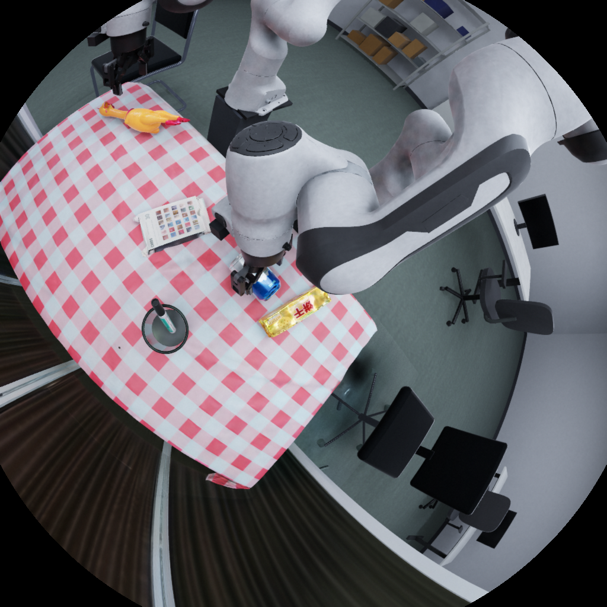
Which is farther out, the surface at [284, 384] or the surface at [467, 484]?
the surface at [467, 484]
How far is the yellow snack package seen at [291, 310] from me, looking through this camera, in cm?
53.3 cm
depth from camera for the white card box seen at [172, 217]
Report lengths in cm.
45.5 cm
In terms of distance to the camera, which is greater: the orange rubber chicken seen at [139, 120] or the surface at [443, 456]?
the surface at [443, 456]
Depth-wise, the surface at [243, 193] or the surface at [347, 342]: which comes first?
the surface at [243, 193]
